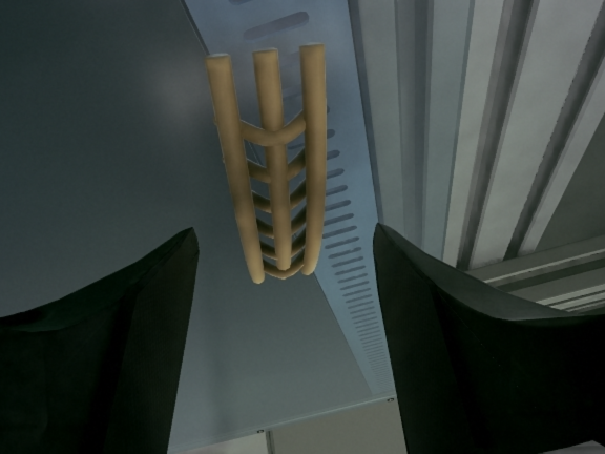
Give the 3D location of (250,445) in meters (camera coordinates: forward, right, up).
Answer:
(0.618, -0.076, -0.317)

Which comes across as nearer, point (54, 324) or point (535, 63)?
point (54, 324)

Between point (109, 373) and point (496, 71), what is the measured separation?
149 mm

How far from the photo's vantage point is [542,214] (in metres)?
0.224

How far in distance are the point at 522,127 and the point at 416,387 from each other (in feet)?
0.360

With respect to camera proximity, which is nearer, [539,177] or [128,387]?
[128,387]

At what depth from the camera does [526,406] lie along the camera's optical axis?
2.37 inches

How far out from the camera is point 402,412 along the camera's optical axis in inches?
4.85

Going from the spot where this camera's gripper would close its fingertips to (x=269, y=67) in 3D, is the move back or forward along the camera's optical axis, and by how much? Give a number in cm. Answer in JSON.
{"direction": "back", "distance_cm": 3.9}

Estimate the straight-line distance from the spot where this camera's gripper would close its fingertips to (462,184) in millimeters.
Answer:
90

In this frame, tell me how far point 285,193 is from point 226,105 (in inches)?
1.38

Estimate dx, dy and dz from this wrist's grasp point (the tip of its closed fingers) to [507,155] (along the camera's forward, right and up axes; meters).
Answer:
(0.030, 0.091, 0.029)

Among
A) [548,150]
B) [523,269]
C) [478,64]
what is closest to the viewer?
[478,64]

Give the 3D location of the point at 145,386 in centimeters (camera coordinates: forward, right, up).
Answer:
(9.9, -3.7, -3.7)

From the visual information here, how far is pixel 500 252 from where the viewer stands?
254 millimetres

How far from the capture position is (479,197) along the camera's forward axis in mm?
211

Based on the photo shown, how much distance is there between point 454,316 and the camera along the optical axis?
3.33 inches

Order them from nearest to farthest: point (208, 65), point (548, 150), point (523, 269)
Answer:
point (208, 65)
point (548, 150)
point (523, 269)

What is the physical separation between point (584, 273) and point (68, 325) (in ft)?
0.879

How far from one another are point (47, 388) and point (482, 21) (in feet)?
0.439

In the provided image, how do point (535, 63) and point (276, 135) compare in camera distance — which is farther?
point (535, 63)

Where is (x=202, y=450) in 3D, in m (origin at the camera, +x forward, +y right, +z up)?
(0.629, -0.150, -0.331)

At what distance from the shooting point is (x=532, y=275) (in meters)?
0.261

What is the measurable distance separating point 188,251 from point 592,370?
0.116m

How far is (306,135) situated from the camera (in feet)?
0.398

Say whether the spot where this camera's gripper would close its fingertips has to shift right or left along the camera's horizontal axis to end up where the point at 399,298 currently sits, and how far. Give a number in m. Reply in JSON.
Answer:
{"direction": "right", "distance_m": 0.035}

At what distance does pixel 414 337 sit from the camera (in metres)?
0.107
